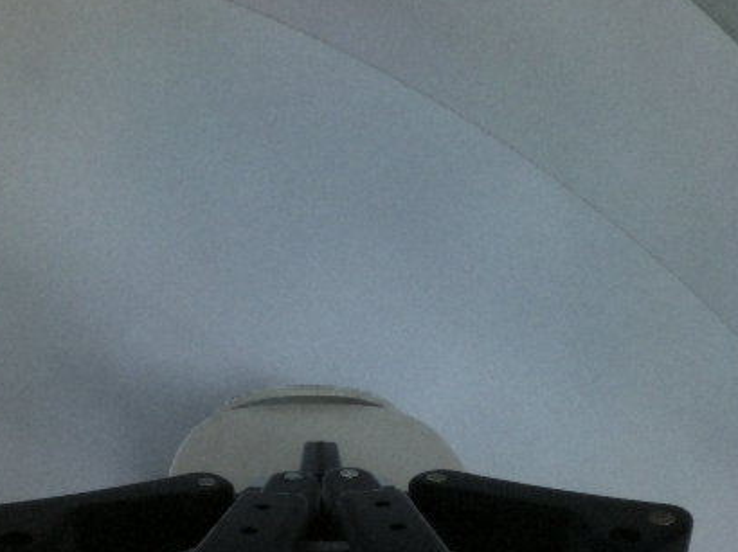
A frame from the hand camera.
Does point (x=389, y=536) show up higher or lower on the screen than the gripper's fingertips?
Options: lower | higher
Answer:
lower
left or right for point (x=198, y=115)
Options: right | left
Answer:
left
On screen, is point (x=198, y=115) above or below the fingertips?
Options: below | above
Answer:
above
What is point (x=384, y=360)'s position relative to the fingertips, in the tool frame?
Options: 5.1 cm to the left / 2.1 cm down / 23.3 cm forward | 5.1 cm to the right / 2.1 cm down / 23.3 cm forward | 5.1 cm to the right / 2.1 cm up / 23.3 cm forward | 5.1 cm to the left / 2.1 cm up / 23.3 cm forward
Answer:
5.1 cm to the right / 2.1 cm up / 23.3 cm forward
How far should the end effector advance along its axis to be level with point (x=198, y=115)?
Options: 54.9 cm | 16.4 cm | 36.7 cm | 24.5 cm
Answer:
24.5 cm
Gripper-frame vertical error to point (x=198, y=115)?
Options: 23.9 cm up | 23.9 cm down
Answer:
23.9 cm up
